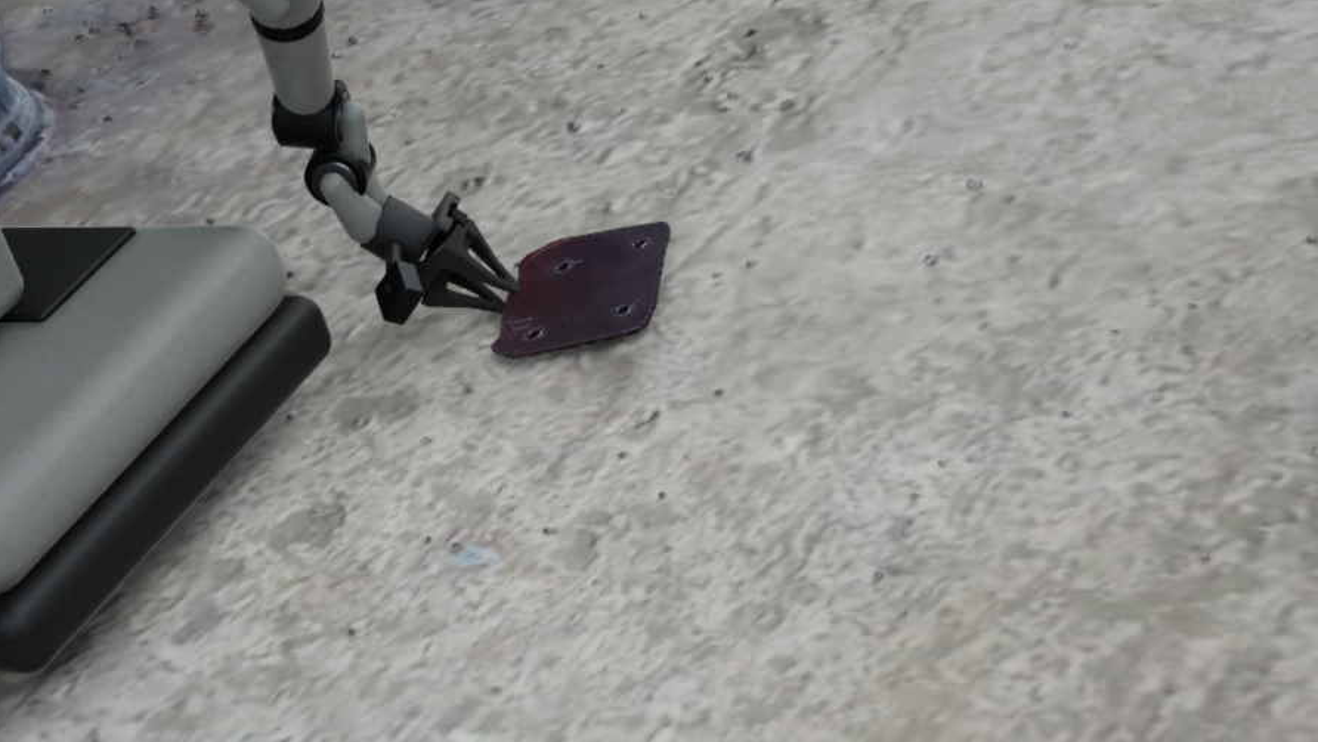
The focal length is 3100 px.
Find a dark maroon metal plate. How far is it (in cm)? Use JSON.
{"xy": [615, 283], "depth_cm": 285.5}
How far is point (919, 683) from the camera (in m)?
2.229
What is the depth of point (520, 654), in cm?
240.9
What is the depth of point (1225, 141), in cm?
276.3
